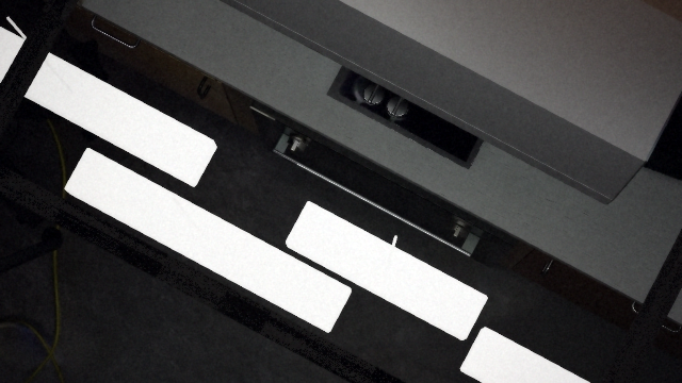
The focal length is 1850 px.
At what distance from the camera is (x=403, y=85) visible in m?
2.924

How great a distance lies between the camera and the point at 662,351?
438.6 cm

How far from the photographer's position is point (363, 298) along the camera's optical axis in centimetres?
440.3

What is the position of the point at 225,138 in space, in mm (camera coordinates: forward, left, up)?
(4449, 278, 127)

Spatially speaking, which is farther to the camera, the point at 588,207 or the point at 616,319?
the point at 616,319

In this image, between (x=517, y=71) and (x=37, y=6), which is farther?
(x=37, y=6)

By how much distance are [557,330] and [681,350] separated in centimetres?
37.1

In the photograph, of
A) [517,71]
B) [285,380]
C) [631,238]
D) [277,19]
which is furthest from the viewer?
[285,380]

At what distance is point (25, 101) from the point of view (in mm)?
3454

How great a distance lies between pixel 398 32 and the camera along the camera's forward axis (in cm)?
272.6

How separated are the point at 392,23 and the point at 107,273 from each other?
6.094 ft

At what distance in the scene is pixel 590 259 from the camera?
354.4 centimetres

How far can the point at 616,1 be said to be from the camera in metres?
2.725

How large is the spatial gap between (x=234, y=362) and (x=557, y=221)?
112.3cm

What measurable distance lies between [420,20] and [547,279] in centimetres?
151.9

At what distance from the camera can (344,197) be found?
4.431 m

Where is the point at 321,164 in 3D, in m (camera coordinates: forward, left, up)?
(4.036, 0.043, 0.059)

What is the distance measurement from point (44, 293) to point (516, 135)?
1.851 meters

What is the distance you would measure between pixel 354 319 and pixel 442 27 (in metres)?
1.766

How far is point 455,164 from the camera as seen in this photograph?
3.566 m

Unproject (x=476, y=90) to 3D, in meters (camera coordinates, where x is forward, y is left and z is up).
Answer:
(2.781, -0.204, 0.152)

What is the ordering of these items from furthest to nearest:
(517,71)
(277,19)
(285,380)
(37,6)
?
(285,380) → (37,6) → (277,19) → (517,71)

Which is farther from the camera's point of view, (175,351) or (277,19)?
(175,351)
